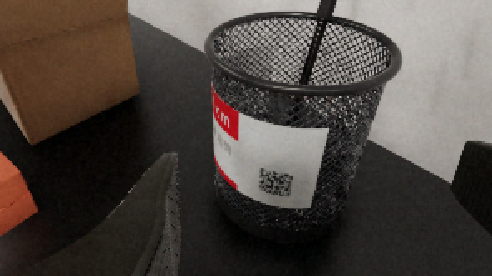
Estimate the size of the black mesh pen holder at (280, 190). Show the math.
True size ≈ 12.8 cm
Edges: (303, 11), (303, 242)
Size in the image = 242 - 11 = 231 px
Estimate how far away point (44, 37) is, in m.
0.23
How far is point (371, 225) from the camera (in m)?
0.19
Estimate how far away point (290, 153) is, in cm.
14.5
